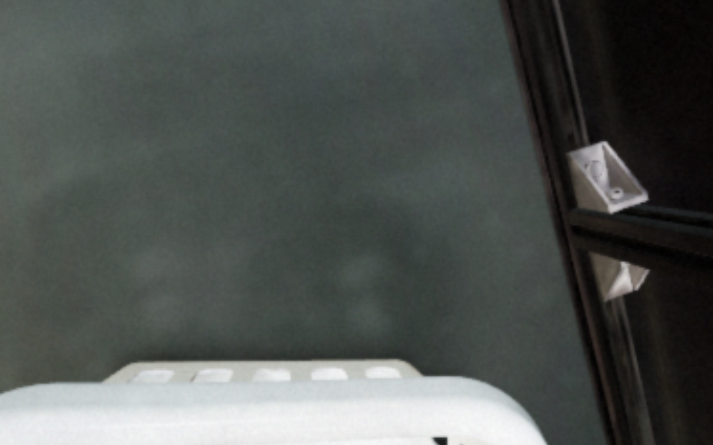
| estimated depth of the spot at (434, 268) (inches) | 10.9 |
| line length the spot at (606, 436) to the spot at (199, 283) (inches) | 9.6 |
| the spot at (480, 386) depth estimate (inches) | 6.8 |
| distance from camera to the spot at (199, 283) (inches) | 10.4 |
